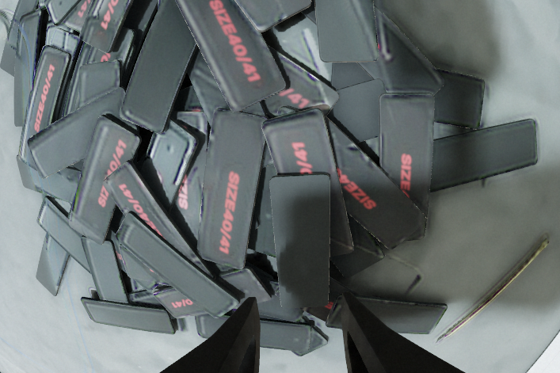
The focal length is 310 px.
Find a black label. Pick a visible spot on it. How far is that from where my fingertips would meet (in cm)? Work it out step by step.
Where the fingertips would meet: at (299, 307), depth ≈ 11.2 cm
Black label: at (304, 276), depth ≈ 13.6 cm
Ahead = object depth − fingertip depth = 13.6 − 11.2 = 2.4 cm
Right of the fingertips ≈ 0.3 cm
Down from the fingertips ≈ -0.6 cm
Total distance = √(ahead² + right² + down²) = √(2.4² + 0.3² + (-0.6)²) = 2.5 cm
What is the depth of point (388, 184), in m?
0.123
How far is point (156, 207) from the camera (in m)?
0.123
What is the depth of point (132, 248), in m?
0.136
